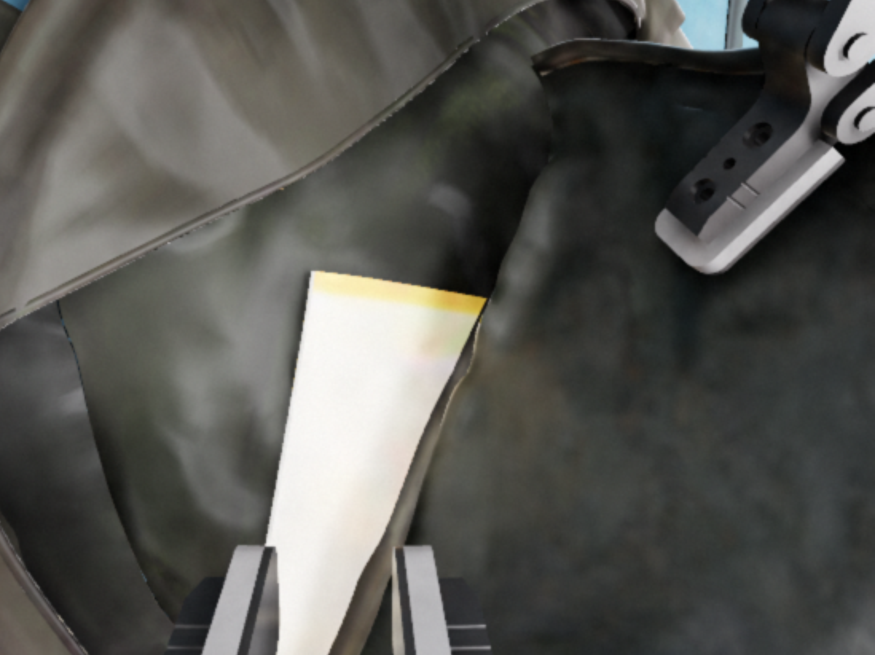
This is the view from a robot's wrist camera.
Is the gripper currently to the right of the surface at (117, 156), so that it must move left?
=> yes
Seen from my wrist camera, is the surface at (117, 156) above or below my line, and how far?
=> up 70 mm
How does the arm need to move the fingertips, in the gripper frame, to reach the surface at (767, 67)?
=> right 95 mm, then up 93 mm, then forward 60 mm
Along the approach direction, how far is the surface at (117, 156) past the fingertips?
=> 90 mm
Operator check: the surface at (217, 419) left or right of TCP?
=> left
